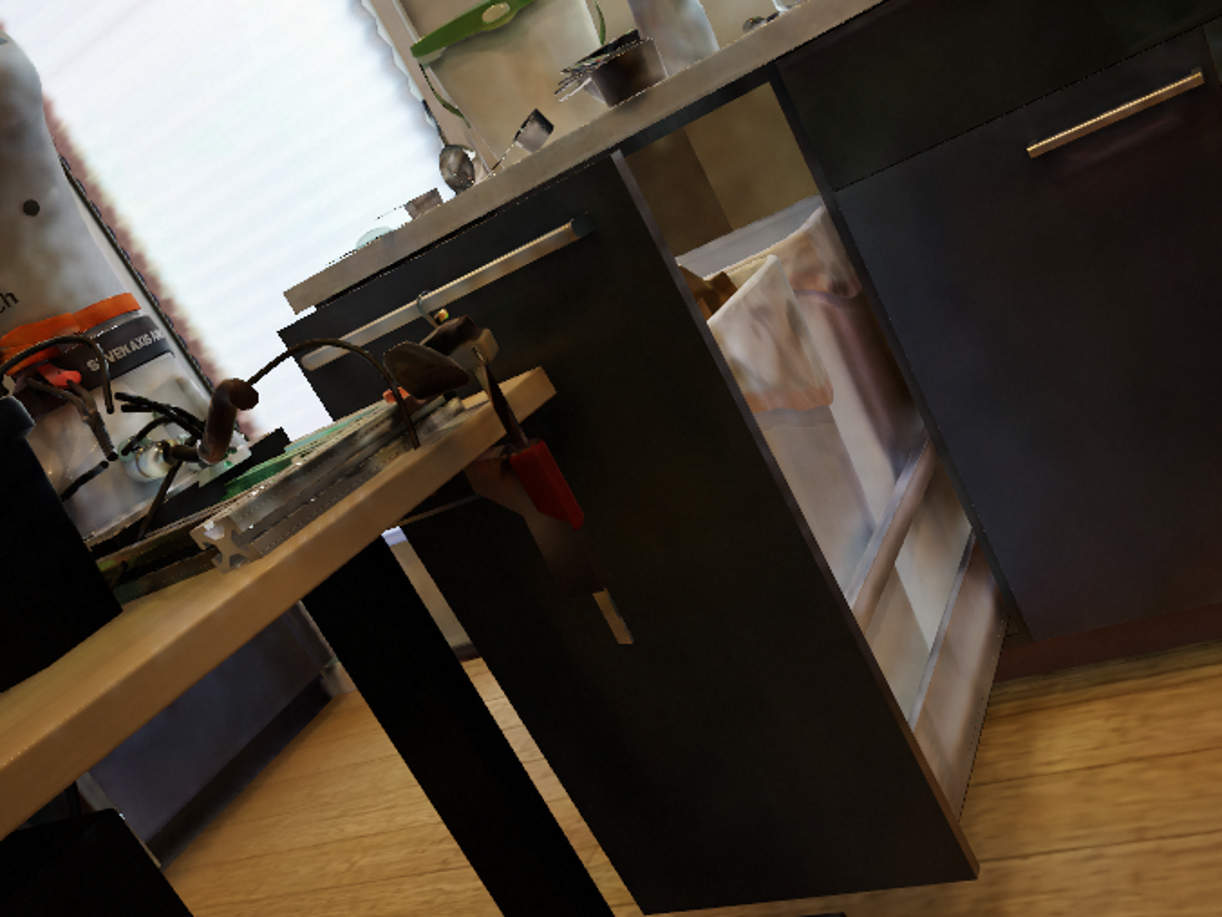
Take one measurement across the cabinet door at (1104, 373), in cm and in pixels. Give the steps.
Physical size ~ 61.9 cm
Endpoints: (1017, 108), (1183, 609)
Apparent size = sqrt((1183 - 1017)**2 + (609 - 108)**2) = 528 px
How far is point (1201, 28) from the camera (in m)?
1.13
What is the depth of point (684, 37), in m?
1.43
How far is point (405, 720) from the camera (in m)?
1.20
